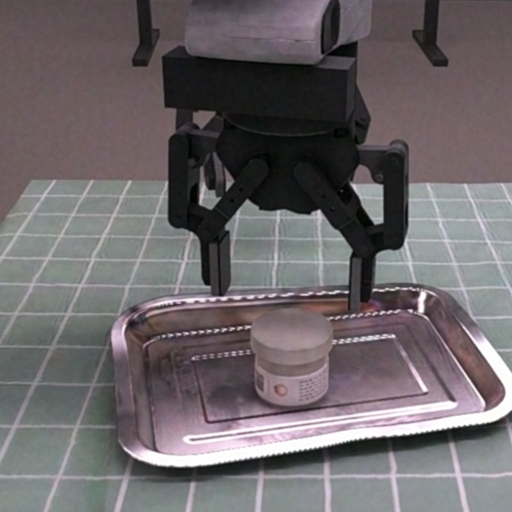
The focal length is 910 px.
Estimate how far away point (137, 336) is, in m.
0.649
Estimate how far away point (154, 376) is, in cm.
61.8
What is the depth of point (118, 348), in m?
0.620
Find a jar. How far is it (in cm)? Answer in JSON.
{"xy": [272, 376], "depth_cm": 57.6}
